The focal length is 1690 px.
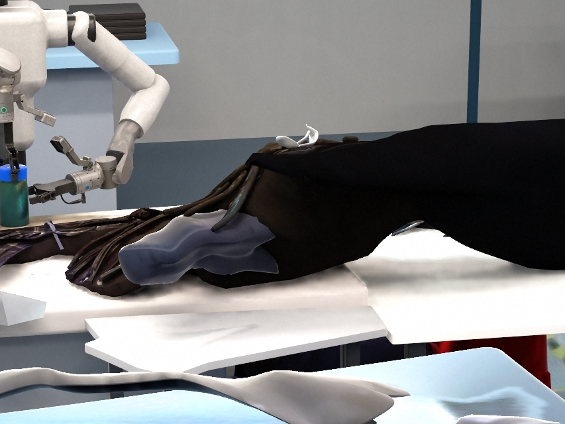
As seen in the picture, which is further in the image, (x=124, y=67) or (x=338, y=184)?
(x=124, y=67)

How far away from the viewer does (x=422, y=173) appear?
360.5cm

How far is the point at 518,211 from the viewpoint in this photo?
384.7cm

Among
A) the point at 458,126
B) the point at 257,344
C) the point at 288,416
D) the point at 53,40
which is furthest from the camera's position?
the point at 53,40

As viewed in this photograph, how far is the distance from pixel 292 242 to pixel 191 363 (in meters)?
0.416

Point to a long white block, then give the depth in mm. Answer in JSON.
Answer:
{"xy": [0, 302], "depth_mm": 3512}

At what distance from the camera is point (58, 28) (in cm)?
444.6

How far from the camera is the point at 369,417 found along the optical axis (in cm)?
258.6

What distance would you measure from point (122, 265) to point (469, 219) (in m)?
0.827

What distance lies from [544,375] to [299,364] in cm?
70.8

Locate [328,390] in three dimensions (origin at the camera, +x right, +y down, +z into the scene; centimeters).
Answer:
(7.5, 28.9, 274.3)

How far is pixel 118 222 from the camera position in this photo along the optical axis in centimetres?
403.3

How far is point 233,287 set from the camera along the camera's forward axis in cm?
377.0

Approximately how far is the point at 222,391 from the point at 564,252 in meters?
1.451

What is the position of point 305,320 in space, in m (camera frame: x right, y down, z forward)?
(0.050, 0.236, 3.676)

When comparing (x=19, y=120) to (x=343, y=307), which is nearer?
(x=343, y=307)

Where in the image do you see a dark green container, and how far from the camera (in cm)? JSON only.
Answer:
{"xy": [9, 208], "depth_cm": 428.9}

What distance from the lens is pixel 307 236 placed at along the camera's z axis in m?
3.713

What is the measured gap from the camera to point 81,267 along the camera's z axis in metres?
3.822
